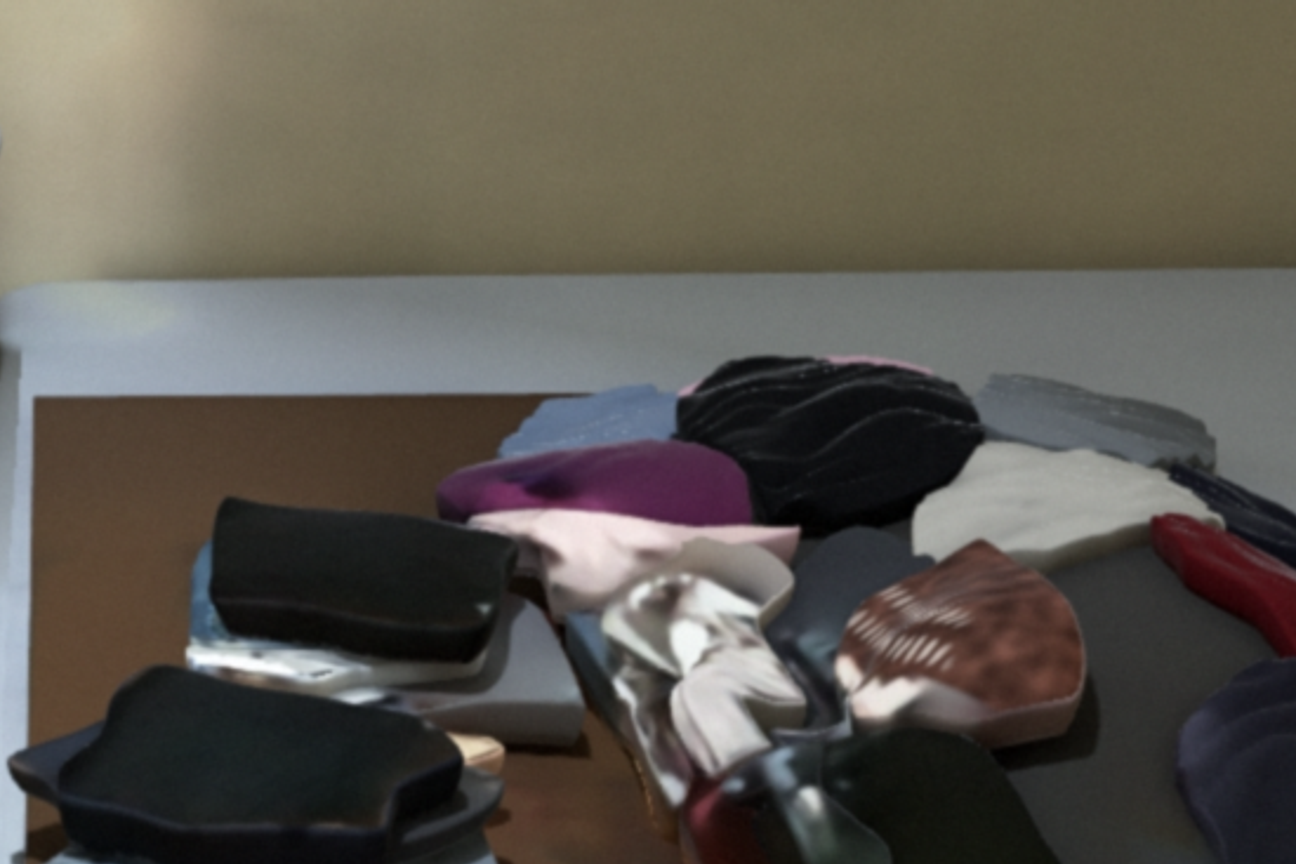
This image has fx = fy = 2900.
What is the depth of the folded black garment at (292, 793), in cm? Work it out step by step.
Real size: about 23.2 cm
Opposite edges: (80, 750), (416, 819)
Apparent size = sqrt((416 - 80)^2 + (819 - 750)^2) = 343 px
Depth = focal length * real size / apparent size = 2900 * 23.2 / 343 = 196.2 cm
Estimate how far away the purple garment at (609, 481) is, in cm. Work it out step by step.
Real size: about 23.7 cm
Opposite edges: (444, 480), (746, 483)
Apparent size = sqrt((746 - 444)^2 + (483 - 480)^2) = 302 px
Depth = focal length * real size / apparent size = 2900 * 23.7 / 302 = 227.6 cm
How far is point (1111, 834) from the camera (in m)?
1.922
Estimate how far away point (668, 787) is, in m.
2.008
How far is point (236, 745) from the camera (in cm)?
189.9
